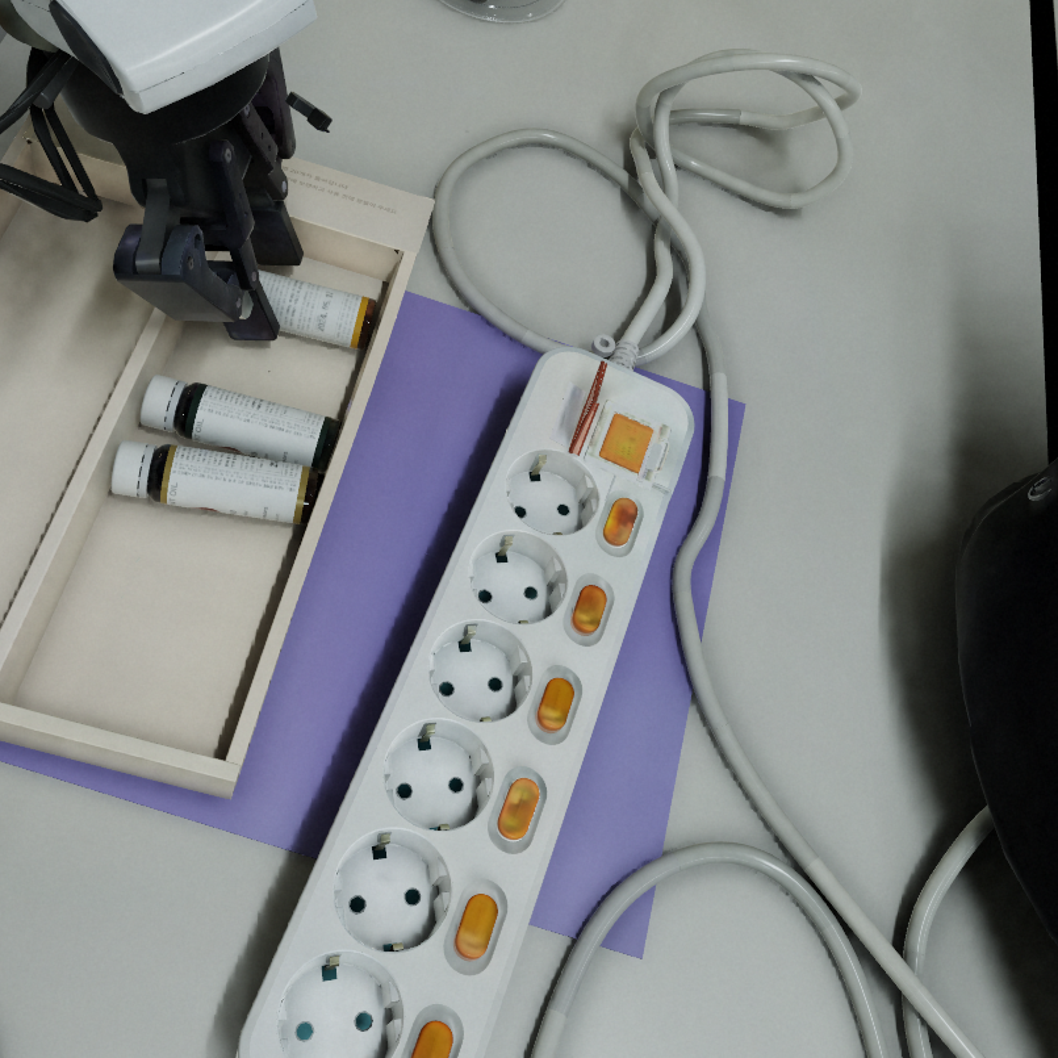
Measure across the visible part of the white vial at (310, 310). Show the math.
Real size ~ 2.3 cm
Endpoints: (304, 336), (317, 285)
Apparent size = sqrt((317 - 304)**2 + (336 - 285)**2) = 53 px
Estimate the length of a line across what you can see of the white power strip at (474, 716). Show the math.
Real size ~ 7.5 cm
Endpoints: (395, 682), (582, 764)
Apparent size = sqrt((582 - 395)**2 + (764 - 682)**2) = 204 px
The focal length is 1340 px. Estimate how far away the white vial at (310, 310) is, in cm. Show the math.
Depth = focal length * real size / apparent size = 1340 * 2.3 / 53 = 58.2 cm
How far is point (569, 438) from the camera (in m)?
0.56
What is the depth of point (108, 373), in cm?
56.7
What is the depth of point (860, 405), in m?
0.67
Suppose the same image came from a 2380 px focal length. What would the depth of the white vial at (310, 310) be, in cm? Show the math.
Depth = focal length * real size / apparent size = 2380 * 2.3 / 53 = 103.3 cm
